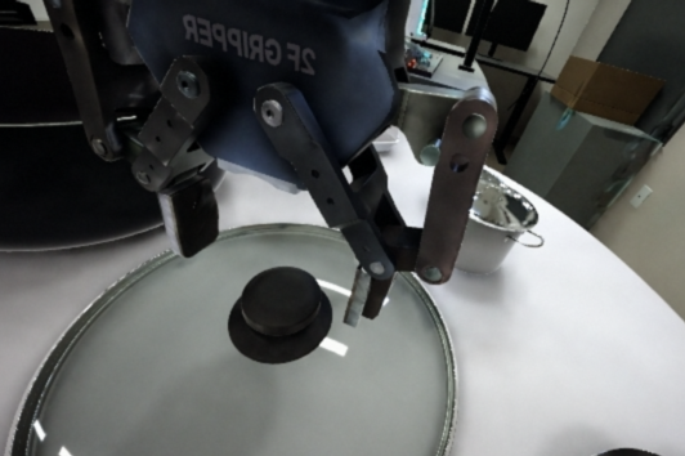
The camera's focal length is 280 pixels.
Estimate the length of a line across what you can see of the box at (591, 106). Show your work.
True span ≈ 54.6 cm
Endpoints: (549, 91), (634, 122)
Span in the image = √((634 − 549)² + (122 − 91)²) = 90 px
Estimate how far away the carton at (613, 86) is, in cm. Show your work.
True span ≈ 53.7 cm
Endpoints: (560, 72), (652, 97)
Span in the image = √((652 − 560)² + (97 − 72)²) = 95 px
Depth = focal length × true span ÷ span in the image = 280 × 53.7 ÷ 95 = 158.3 cm
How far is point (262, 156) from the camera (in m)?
0.092
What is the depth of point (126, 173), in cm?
19.7
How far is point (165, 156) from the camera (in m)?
0.096
